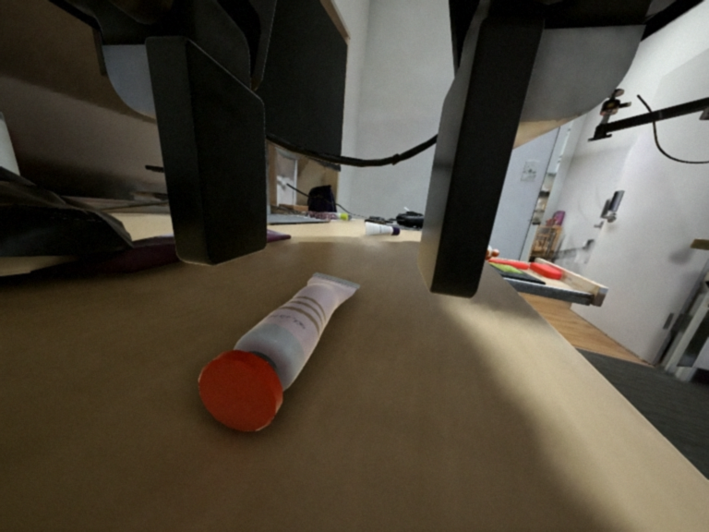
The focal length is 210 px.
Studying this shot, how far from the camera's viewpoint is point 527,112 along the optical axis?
28 millimetres

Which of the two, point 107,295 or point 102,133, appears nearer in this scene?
point 107,295

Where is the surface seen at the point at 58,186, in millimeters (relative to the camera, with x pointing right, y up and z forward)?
(-588, 159, 419)

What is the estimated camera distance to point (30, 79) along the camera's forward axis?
0.37 m

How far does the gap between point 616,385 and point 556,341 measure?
185.5 cm

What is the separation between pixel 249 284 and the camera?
11.4cm

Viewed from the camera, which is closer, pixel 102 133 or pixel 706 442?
pixel 102 133

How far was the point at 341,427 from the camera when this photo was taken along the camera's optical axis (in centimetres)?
4.5

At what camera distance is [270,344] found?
44 mm

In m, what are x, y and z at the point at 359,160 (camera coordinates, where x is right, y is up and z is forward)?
(0.004, 0.080, 0.160)

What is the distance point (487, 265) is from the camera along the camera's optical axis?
0.748 feet

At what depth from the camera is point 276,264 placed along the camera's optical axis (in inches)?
6.08

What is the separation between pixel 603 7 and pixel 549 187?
1.80m

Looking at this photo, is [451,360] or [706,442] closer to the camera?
[451,360]

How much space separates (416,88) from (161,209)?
1.76 meters

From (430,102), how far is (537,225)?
109.6 cm

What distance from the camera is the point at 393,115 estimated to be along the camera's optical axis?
1564 mm
